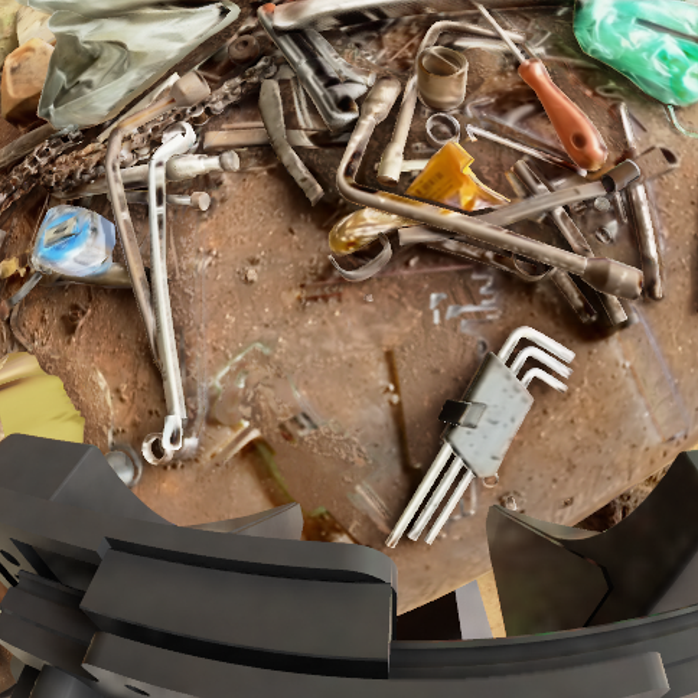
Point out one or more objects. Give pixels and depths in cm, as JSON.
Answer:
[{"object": "green plastic bag", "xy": [695, 58], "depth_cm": 27.0}]

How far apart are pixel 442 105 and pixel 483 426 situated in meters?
0.243

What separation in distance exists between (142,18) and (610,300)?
0.449 meters

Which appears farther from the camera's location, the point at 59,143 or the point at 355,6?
the point at 59,143

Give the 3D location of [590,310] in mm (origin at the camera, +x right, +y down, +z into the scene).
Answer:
(163, -25, 279)

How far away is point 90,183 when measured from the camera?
0.351 metres

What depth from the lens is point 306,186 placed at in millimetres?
318

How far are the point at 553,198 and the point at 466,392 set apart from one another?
15.1 cm

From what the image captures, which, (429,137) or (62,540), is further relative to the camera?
(429,137)

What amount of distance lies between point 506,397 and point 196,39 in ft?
1.287

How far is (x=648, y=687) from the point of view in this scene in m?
0.023

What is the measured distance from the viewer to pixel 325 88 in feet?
1.025

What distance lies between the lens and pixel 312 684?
0.092 ft

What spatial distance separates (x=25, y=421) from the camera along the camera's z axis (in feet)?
0.926

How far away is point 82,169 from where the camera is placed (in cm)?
33.5

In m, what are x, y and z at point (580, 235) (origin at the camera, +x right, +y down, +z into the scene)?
(0.162, -0.079, 0.285)

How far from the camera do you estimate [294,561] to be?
38 mm

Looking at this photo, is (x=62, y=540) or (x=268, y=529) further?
(x=268, y=529)
